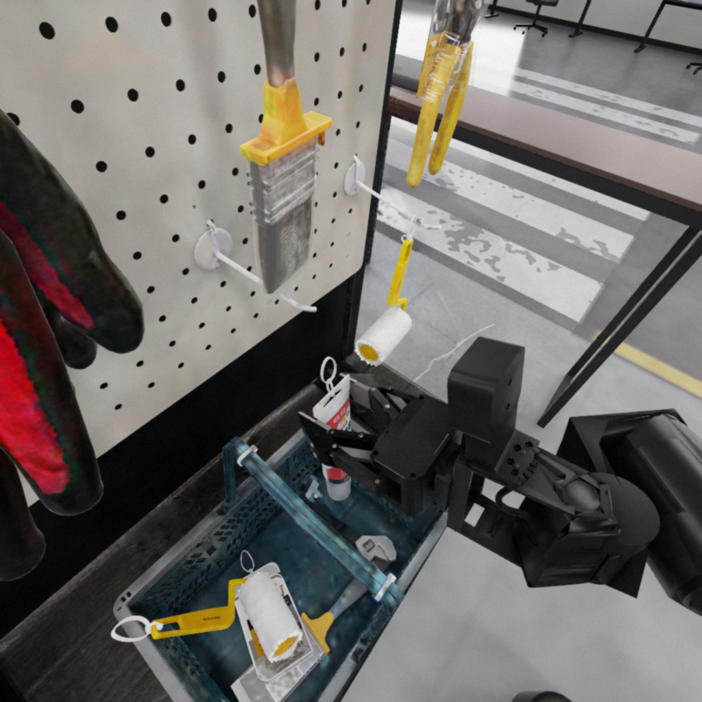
Q1. The paint brush at (275,187) and the yellow handled pliers at (443,77): distance in millimetres? Digits only.
A1. 164

Q2. Give me the range from the camera to the paint brush at (275,187). I need it in millimetres. Digits only.
A2. 193

Q3. How far away does the yellow handled paint roller at (273,632) sit from the point where this was shot in millimetres? Digits only.
A3. 408

Q4. Where along the depth axis is the surface at (477,446), counting from the camera in millimetres? Digits only.
A4. 239

Q5. Now find how far the surface at (368,430) is from the yellow handled paint roller at (273,632). I need it in millimetres. Digits only.
A5. 319

